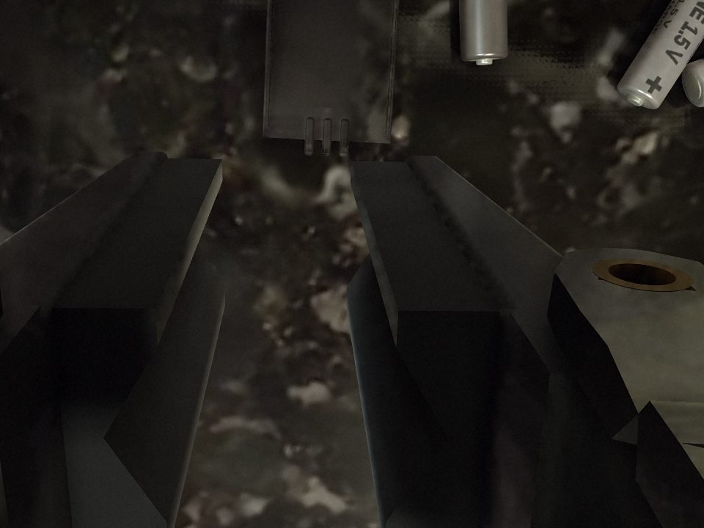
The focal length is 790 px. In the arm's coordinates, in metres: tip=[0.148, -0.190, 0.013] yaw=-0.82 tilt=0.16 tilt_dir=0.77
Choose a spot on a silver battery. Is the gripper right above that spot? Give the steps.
Silver battery: at (475, 37)
Where the gripper would land: (290, 192)
Error right in the picture: about 0.039 m
Error up in the picture: about 0.035 m
Picture right, in the arm's axes = (cos(yaw), sin(yaw)) = (cos(-0.82), sin(-0.82)) = (0.682, -0.731)
Picture up, in the arm's axes = (-sin(yaw), cos(yaw)) = (0.731, 0.682)
Move = error right * picture right + error up * picture up = 0.039 * (0.682, -0.731) + 0.035 * (0.731, 0.682) = (0.052, -0.005) m
New position = tip + move = (0.148, -0.190) + (0.052, -0.005) = (0.200, -0.195) m
Distance to move = sqrt(0.052^2 + (-0.005)^2) = 0.052 m
Lined up (within 0.02 m)? 0.052 >= 0.02, so no
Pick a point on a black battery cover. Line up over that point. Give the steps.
Black battery cover: at (327, 70)
Where the gripper would land: (290, 192)
Error right in the picture: about 0.008 m
Error up in the picture: about 0.027 m
Picture right, in the arm's axes = (cos(yaw), sin(yaw)) = (cos(-0.82), sin(-0.82)) = (0.682, -0.731)
Picture up, in the arm's axes = (-sin(yaw), cos(yaw)) = (0.731, 0.682)
Move = error right * picture right + error up * picture up = 0.008 * (0.682, -0.731) + 0.027 * (0.731, 0.682) = (0.025, 0.013) m
New position = tip + move = (0.148, -0.190) + (0.025, 0.013) = (0.173, -0.177) m
Distance to move = sqrt(0.025^2 + 0.013^2) = 0.028 m
Lined up before moving (within 0.02 m)? 0.028 >= 0.02, so no
